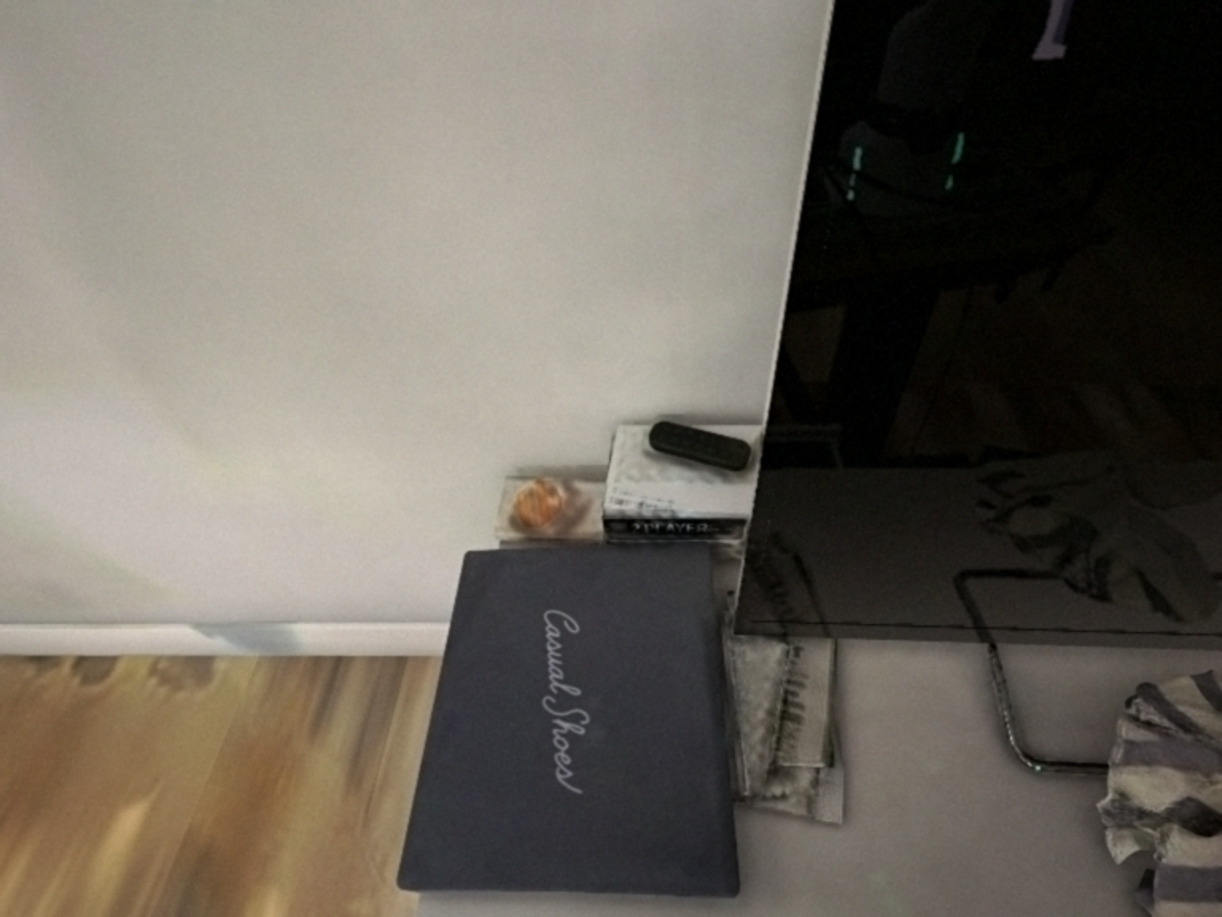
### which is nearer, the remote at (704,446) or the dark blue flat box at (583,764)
the dark blue flat box

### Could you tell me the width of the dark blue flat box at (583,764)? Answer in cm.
27.1 centimeters

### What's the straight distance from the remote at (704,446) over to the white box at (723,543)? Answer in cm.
10.7 centimeters

